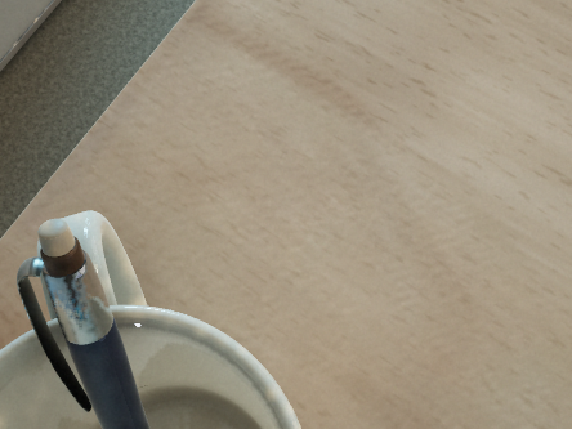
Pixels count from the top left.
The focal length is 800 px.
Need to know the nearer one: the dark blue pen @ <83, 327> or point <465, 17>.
The dark blue pen @ <83, 327>
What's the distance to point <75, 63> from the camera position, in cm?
130.8 centimetres
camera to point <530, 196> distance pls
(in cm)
27.7 centimetres
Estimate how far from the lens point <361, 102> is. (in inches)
11.4 inches
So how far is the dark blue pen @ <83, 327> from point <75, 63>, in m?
1.232 metres
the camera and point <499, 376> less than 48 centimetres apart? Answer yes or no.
Yes
